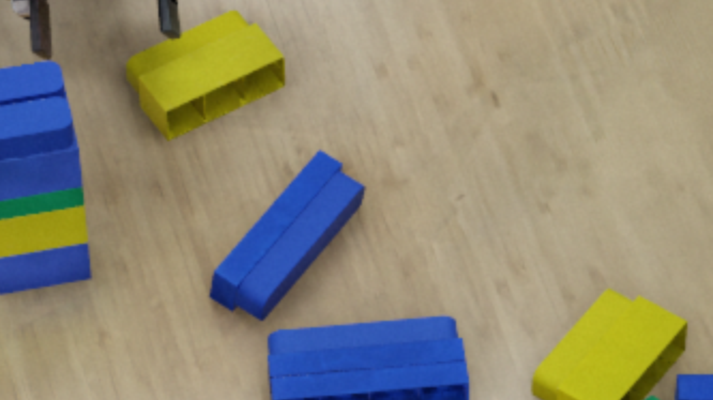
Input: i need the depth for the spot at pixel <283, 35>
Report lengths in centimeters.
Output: 277 cm
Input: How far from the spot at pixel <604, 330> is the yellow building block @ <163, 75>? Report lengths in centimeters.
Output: 37 cm
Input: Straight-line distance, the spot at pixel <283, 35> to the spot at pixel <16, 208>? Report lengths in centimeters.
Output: 30 cm
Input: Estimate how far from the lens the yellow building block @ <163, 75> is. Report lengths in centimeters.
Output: 270 cm
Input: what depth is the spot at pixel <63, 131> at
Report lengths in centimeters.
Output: 251 cm
